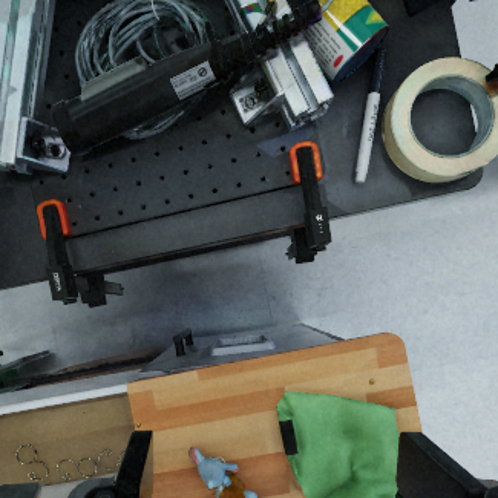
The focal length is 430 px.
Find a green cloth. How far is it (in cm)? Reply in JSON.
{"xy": [344, 452], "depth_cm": 59.5}
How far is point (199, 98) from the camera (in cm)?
43.8
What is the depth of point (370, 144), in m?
0.432
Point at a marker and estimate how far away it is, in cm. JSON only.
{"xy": [376, 92], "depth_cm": 43.0}
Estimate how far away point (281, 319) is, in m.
1.177
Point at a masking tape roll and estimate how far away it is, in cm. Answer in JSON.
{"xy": [419, 158], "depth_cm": 41.5}
